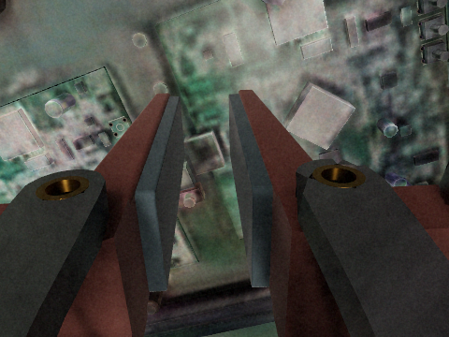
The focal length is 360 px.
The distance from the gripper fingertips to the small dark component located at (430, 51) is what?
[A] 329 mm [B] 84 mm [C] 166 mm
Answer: [B] 84 mm
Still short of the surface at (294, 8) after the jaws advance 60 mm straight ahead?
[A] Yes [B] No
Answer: [B] No
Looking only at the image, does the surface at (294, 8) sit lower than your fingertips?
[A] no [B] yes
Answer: [A] no
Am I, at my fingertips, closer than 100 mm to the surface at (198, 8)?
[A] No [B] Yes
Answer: [B] Yes
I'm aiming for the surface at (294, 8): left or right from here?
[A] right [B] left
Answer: [A] right
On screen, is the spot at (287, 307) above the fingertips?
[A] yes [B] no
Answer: [B] no
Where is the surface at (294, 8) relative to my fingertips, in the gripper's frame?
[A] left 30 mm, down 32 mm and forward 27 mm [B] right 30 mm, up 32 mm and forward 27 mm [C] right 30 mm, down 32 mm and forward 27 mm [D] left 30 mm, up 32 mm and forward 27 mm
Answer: [B] right 30 mm, up 32 mm and forward 27 mm
